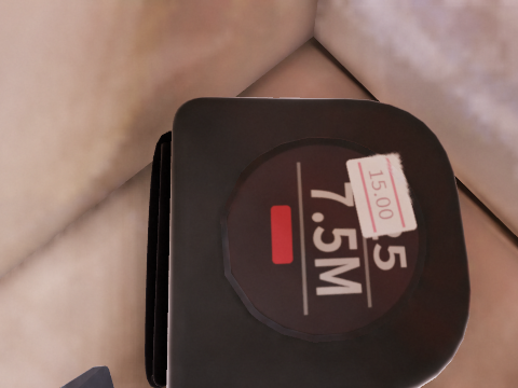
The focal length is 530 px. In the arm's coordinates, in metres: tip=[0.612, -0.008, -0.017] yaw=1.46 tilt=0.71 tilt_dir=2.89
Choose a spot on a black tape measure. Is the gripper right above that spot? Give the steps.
Black tape measure: pixel (267, 267)
Going straight down, the gripper lands at: (316, 371)
Gap right in the image ≈ -0.012 m
Gap up in the image ≈ 0.026 m
Image right, in the arm's axes = (cos(yaw), sin(yaw)) = (cos(1.46), sin(1.46)) = (0.111, 0.994)
Image up, in the arm's axes = (-sin(yaw), cos(yaw)) = (-0.994, 0.111)
Move = gap right × image right + gap up × image up = -0.012 × (0.111, 0.994) + 0.026 × (-0.994, 0.111) = (-0.027, -0.009) m
Goal = tip + move = (0.612, -0.008) + (-0.027, -0.009) = (0.585, -0.017) m
Distance to move = √((-0.027)² + (-0.009)²) = 0.028 m
Lined up (within 0.02 m)? 0.028 ≥ 0.02, so no
